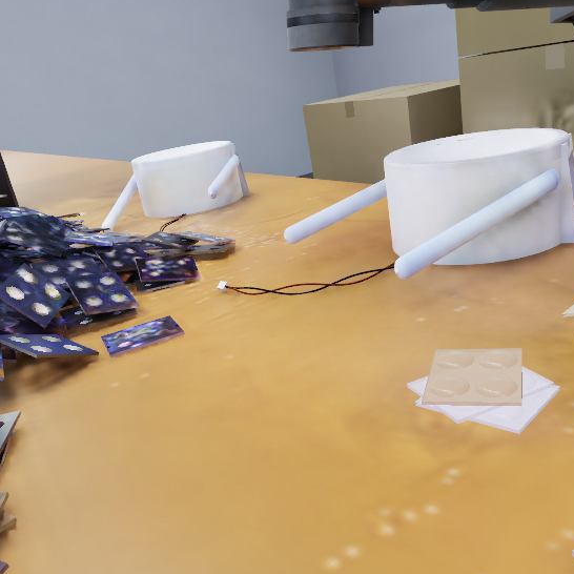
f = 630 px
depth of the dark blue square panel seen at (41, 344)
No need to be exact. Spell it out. Twenty-seven centimetres.
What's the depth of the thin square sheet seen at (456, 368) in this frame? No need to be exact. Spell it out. Twenty centimetres.
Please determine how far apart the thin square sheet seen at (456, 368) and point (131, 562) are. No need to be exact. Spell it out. Eleven centimetres.
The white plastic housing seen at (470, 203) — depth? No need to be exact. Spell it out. Thirty centimetres.
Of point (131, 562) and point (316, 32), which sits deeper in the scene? Point (316, 32).
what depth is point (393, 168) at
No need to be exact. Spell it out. Thirty-three centimetres.
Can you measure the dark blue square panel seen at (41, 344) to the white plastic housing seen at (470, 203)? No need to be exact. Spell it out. Twenty-one centimetres.
